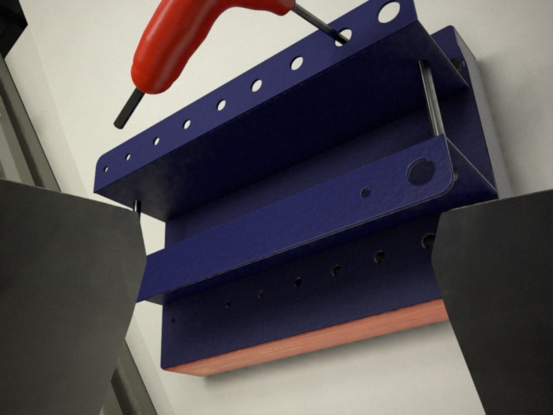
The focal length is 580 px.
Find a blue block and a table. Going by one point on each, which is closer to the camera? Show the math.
Blue block: at (223, 203), depth ≈ 31.5 cm
Table: at (62, 156), depth ≈ 51.6 cm
Compare the depths: 31.5 < 51.6
Closer to the camera: blue block
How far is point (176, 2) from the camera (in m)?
0.18
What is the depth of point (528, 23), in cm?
27.3
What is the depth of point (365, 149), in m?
0.27
